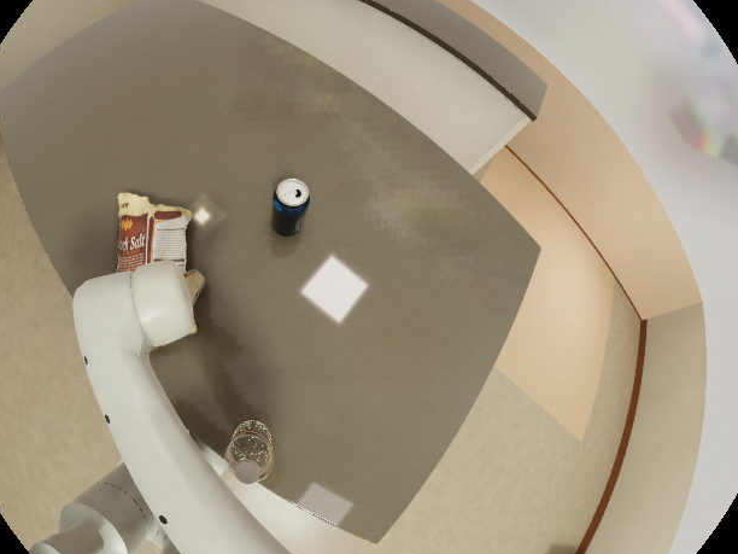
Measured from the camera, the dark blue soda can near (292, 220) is 50.2 cm away.
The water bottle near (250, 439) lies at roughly 31.0 cm from the camera.
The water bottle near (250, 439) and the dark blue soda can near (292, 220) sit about 35.7 cm from each other.
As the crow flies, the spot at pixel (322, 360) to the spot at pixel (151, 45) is 116.0 cm.
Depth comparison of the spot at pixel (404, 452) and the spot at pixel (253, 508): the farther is the spot at pixel (253, 508).
